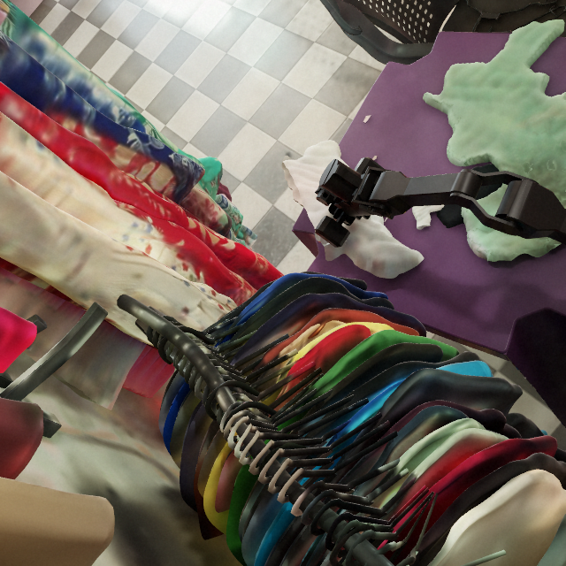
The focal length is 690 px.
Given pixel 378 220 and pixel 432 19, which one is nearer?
pixel 378 220

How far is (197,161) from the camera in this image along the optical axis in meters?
1.432

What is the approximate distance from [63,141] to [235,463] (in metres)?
0.552

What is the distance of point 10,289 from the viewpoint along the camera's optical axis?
1.162 m

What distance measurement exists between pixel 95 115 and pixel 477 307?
0.770m

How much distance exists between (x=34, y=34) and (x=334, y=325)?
2.106ft

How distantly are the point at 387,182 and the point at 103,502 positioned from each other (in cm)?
76.0

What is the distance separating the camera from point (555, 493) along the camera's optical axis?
86.0cm

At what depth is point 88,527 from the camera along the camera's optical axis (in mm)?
620

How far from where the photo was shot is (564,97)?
1.385 m

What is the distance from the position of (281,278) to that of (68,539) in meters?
0.555

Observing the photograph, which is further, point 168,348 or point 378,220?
point 378,220

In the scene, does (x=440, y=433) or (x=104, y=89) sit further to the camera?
(x=104, y=89)

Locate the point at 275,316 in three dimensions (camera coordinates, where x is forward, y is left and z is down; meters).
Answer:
(1.012, 0.011, 0.049)

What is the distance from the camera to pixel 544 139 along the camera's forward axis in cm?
136.2

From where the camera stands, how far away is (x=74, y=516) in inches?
23.96

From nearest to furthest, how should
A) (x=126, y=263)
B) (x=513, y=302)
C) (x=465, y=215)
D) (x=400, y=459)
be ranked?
(x=400, y=459) < (x=126, y=263) < (x=513, y=302) < (x=465, y=215)

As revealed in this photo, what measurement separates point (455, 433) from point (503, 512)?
0.104m

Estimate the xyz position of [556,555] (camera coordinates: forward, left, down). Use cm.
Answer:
(74.3, -29.5, 29.4)

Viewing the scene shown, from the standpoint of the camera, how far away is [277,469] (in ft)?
2.659

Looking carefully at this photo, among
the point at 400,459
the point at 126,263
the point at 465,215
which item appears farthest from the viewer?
the point at 465,215

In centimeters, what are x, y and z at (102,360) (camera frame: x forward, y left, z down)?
(133.7, 35.1, 15.0)

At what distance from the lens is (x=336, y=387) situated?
0.925 meters
